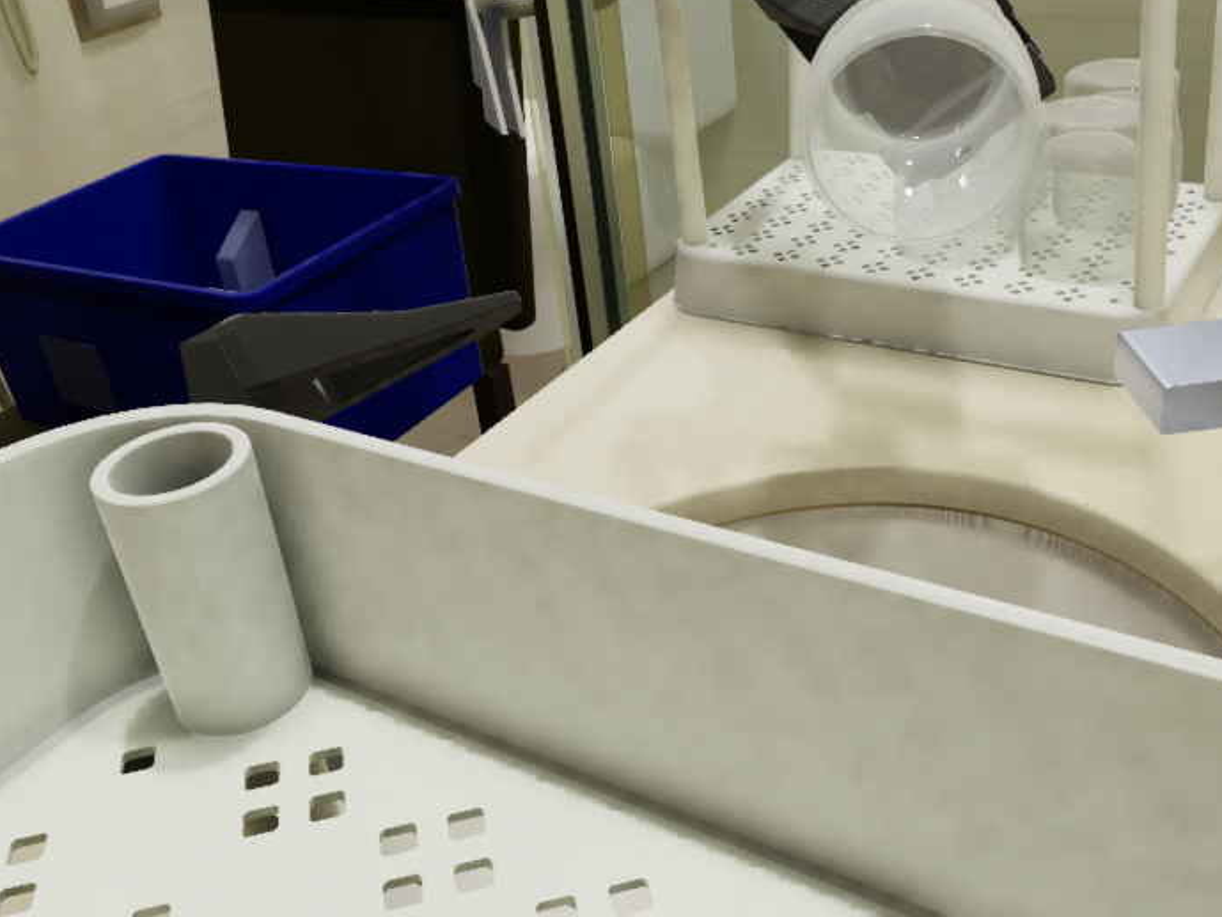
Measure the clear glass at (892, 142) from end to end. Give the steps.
Actual size ≈ 7.3 cm
Edges: (828, 210), (1009, 23)
Size in pixels = √((1009 - 828)² + (210 - 23)²) = 260 px
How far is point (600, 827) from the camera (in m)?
0.156
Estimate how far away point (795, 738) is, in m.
0.143
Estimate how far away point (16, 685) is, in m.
0.178
